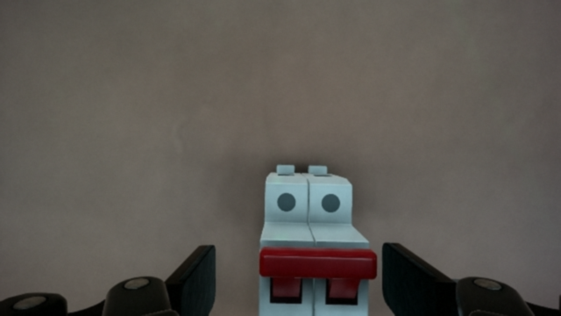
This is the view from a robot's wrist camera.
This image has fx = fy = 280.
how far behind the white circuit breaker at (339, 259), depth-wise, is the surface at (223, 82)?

8.4 cm

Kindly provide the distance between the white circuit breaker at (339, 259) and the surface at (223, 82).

12.2 cm

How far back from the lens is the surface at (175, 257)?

16.4 cm

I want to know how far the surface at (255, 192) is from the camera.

16.4 cm

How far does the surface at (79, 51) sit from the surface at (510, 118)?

25.5 cm

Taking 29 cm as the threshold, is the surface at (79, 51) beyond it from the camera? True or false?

false

